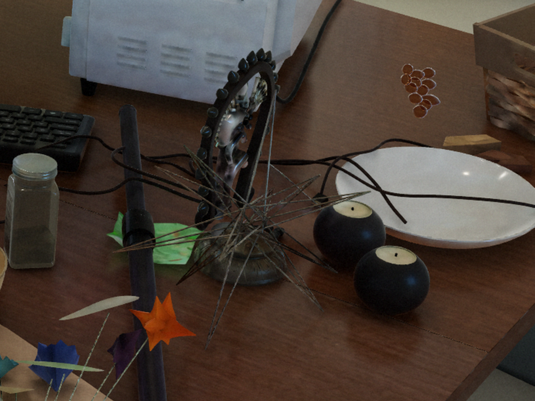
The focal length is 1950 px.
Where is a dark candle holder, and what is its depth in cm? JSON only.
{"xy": [397, 290], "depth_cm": 184.5}
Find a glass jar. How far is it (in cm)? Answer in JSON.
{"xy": [25, 233], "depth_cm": 187.1}
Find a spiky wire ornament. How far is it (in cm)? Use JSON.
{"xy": [249, 206], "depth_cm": 177.6}
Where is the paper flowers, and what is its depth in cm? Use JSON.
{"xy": [166, 325], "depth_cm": 154.0}
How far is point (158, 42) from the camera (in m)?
2.212
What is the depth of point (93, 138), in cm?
212.6
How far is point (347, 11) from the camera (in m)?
2.601
